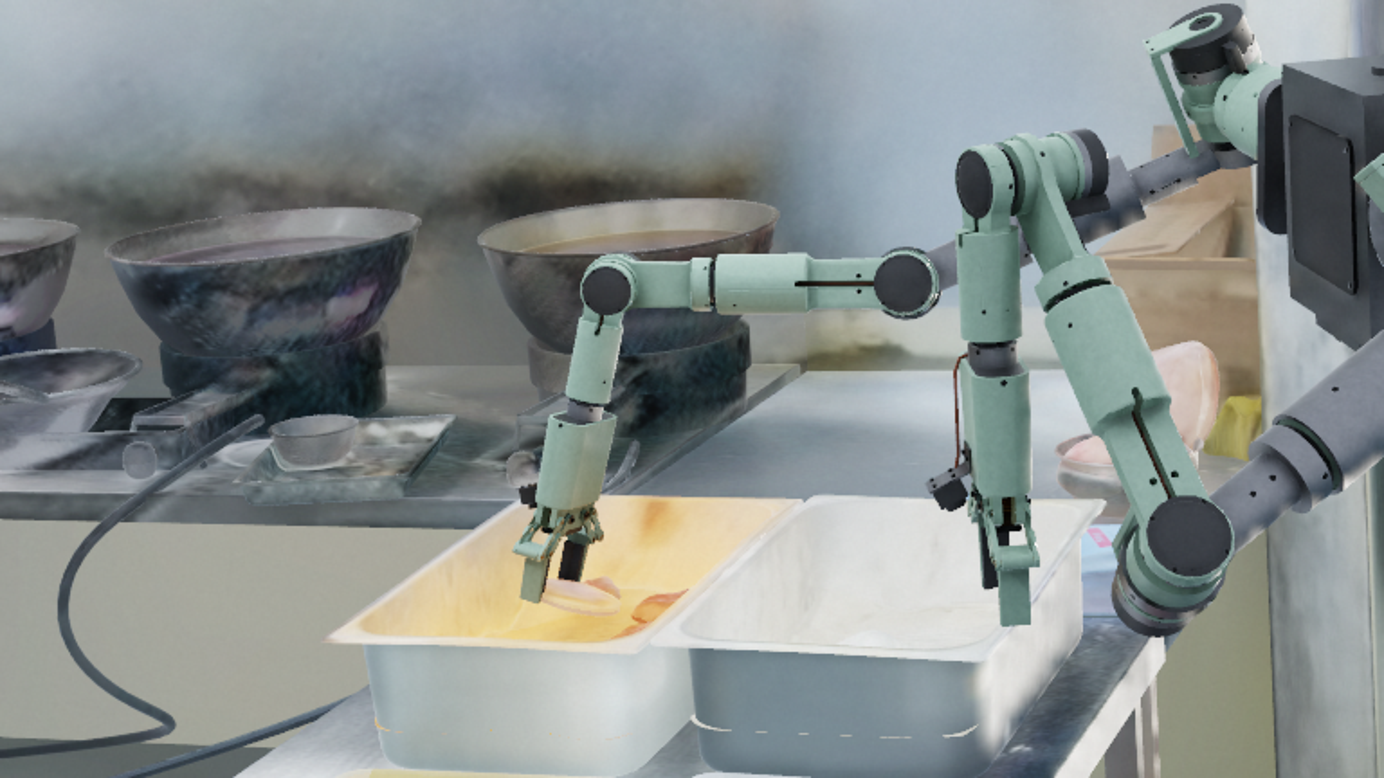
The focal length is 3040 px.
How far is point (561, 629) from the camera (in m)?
3.255
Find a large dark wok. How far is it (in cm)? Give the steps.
Position in the image: (170, 283)
Opposite edges: (128, 297), (407, 269)
Size in the image = √((407 − 128)² + (297 − 269)²) = 280 px
Real size ≈ 40.8 cm
Depth = focal length × real size / size in the image = 3040 × 40.8 / 280 = 443.0 cm
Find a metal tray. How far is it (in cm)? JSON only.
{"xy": [265, 481], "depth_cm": 398.8}
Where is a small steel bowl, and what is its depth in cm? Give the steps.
Position in the image: (310, 434)
Opposite edges: (275, 444), (354, 436)
Size in the image = √((354 − 275)² + (444 − 436)²) = 79 px
Real size ≈ 10.9 cm
Depth = focal length × real size / size in the image = 3040 × 10.9 / 79 = 419.4 cm
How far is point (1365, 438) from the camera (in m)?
2.223
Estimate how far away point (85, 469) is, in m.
4.285
